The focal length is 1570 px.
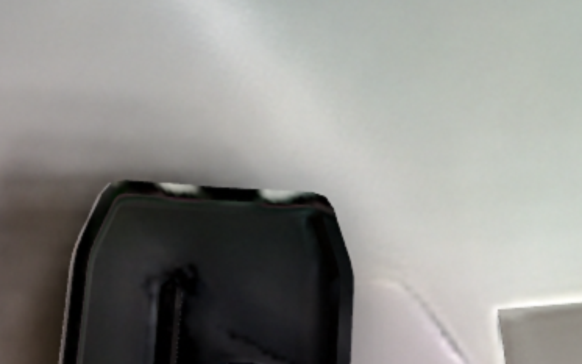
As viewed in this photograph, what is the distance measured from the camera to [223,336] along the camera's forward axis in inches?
11.14

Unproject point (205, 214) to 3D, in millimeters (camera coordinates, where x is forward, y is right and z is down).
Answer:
(289, -16, 6)

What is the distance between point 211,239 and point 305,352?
2.7 cm

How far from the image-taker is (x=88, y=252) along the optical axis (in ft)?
0.92

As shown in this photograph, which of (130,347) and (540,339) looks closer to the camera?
(130,347)

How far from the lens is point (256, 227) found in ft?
0.95

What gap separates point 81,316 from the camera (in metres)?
0.28

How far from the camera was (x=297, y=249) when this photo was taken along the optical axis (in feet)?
0.94

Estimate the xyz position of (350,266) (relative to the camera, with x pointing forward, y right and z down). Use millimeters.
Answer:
(282, 11, 15)

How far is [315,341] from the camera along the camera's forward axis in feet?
0.93

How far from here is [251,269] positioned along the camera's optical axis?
0.29 m

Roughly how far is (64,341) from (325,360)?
0.154ft

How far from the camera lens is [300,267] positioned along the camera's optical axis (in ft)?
0.94

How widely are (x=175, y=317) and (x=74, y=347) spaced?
0.062 ft

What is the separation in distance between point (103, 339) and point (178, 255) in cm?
2.1

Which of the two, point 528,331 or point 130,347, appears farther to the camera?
point 528,331

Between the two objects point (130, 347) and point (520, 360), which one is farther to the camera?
point (520, 360)

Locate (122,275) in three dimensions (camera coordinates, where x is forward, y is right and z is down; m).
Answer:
(0.285, -0.031, 0.017)

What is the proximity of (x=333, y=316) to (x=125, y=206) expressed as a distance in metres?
0.04

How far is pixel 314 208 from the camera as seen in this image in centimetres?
28.6
